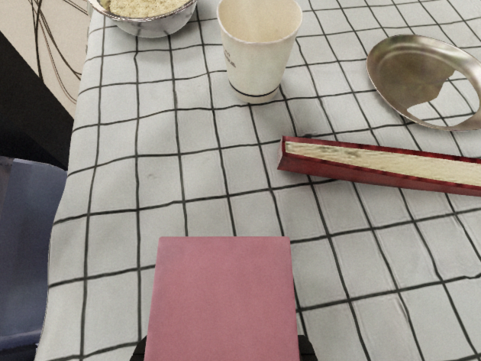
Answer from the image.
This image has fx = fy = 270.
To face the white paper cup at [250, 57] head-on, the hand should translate 0.7 in to the right and 6.2 in up.
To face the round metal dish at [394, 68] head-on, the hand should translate 7.3 in to the right and 6.8 in up.
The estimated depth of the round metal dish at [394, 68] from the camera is 12.3 in.
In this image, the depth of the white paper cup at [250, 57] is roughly 8.8 in.
